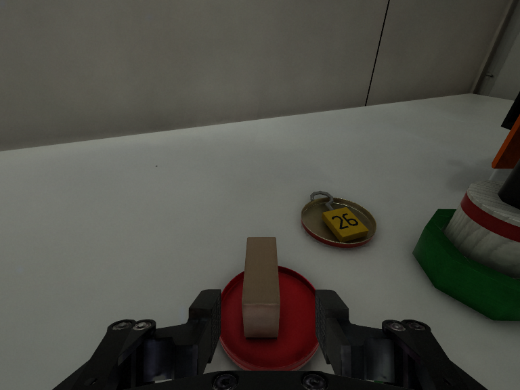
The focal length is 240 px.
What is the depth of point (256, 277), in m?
0.12
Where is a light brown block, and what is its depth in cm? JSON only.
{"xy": [265, 255], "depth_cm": 13.3}
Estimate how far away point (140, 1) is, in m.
0.34
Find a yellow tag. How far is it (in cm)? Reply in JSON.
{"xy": [344, 217], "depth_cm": 21.3}
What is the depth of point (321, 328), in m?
0.09
